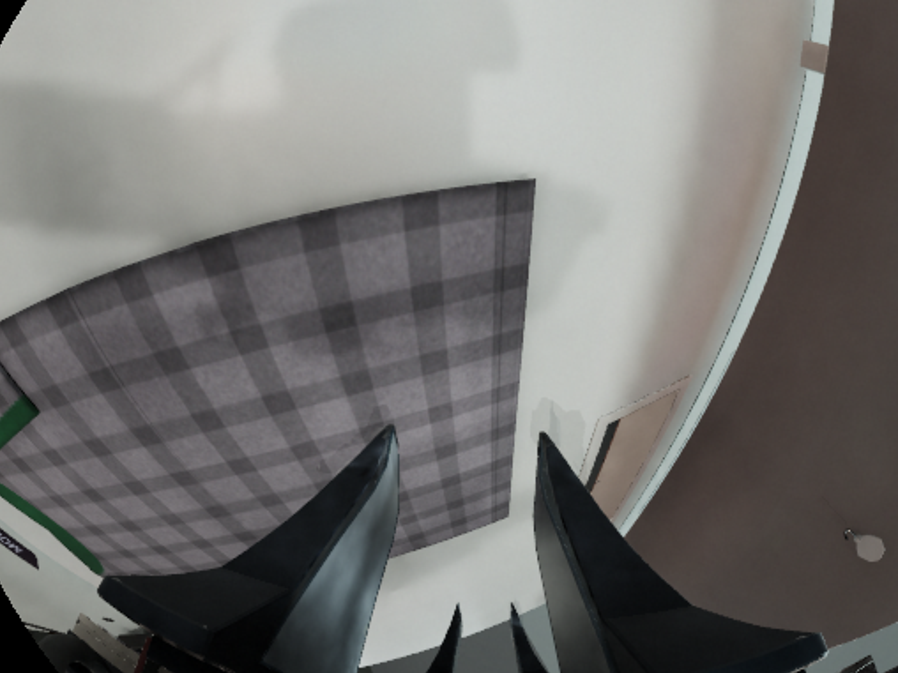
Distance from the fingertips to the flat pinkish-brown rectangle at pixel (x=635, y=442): 33.2 centimetres.
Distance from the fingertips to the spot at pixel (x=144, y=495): 22.8 centimetres.
